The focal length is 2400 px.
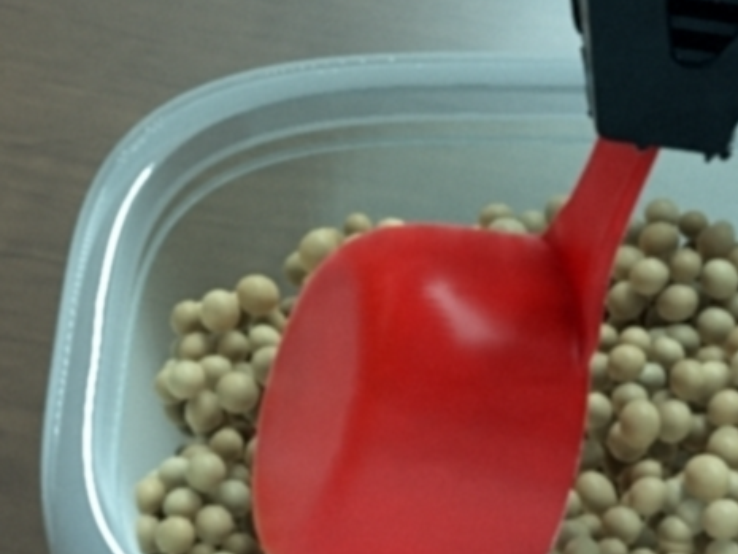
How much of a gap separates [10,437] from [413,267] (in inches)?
4.87

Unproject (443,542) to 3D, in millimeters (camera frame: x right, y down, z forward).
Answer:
(10, 37, 334)

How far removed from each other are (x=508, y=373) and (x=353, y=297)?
0.089 feet

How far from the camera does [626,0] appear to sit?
0.298m

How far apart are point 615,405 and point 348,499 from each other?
2.63 inches

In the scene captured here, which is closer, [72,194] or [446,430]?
[446,430]

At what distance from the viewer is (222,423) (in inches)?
15.58

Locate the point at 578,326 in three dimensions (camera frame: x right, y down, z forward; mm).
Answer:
(30, 7, 340)

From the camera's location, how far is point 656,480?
0.371 metres

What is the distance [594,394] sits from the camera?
0.384 meters

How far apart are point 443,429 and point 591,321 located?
1.03 inches

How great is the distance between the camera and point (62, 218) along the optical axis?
470mm

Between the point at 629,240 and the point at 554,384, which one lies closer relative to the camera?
the point at 554,384

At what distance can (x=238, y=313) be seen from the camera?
1.300 feet

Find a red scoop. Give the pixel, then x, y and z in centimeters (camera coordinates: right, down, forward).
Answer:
[442, 510], at (1.0, 3.2, 33.2)

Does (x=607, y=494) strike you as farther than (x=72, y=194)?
No

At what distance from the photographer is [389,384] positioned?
1.091 feet

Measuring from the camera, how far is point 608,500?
14.78 inches
